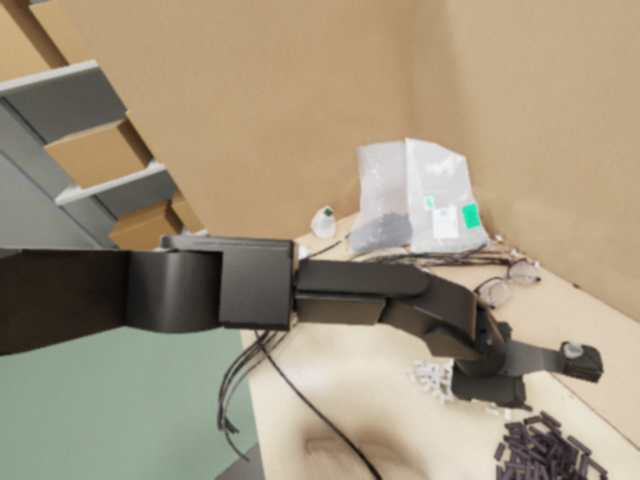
**Question:** Let's figure out how wide the small whitish container is. Give it in cm.
**Answer:** 7.0 cm.

**Question:** How do the small whitish container and the eyeglasses compare, which is closer to the camera?
**Answer:** The eyeglasses.

**Question:** Estimate the true distance between the small whitish container at (x=319, y=226) and the eyeglasses at (x=521, y=273). Give it in cm.
**Answer:** 45.9 cm.

